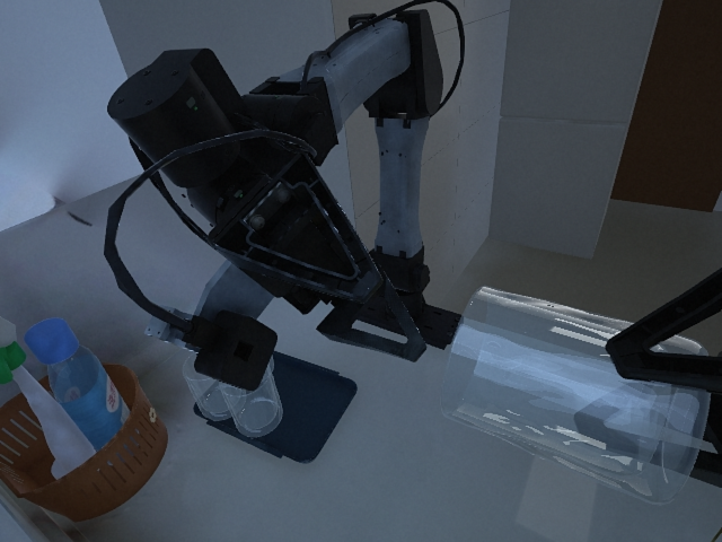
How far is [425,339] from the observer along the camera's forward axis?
69.4 cm

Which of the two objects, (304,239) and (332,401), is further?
(332,401)

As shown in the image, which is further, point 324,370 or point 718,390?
point 324,370

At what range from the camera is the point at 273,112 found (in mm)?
327

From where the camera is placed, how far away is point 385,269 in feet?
2.082

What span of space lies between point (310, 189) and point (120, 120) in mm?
126

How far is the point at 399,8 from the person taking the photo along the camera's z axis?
45.6 cm

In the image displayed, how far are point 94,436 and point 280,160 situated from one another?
0.439 metres

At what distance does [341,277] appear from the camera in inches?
7.56

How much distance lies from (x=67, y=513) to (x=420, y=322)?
0.531m

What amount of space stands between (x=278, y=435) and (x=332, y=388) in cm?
10.4

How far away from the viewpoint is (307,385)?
2.114 feet

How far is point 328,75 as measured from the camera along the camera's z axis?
1.186ft

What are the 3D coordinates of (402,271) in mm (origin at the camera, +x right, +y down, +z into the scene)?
(62, 1, 621)

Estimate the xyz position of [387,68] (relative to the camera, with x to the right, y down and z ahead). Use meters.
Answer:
(0.029, -0.220, 0.451)

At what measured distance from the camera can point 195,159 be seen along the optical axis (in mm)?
264

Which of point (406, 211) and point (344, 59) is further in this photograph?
point (406, 211)
